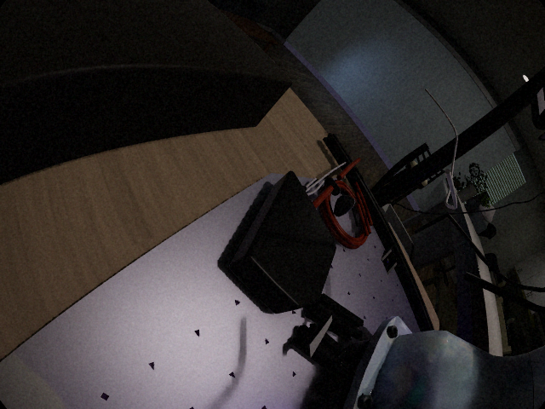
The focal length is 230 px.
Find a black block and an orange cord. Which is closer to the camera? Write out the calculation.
Black block: at (292, 226), depth ≈ 19.4 cm
Orange cord: at (329, 218), depth ≈ 27.2 cm
Compare the depths: 19.4 < 27.2
Closer to the camera: black block
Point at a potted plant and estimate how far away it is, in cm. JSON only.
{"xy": [485, 200], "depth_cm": 105.9}
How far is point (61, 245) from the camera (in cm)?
11.1
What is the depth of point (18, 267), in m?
0.08
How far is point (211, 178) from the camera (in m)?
0.22
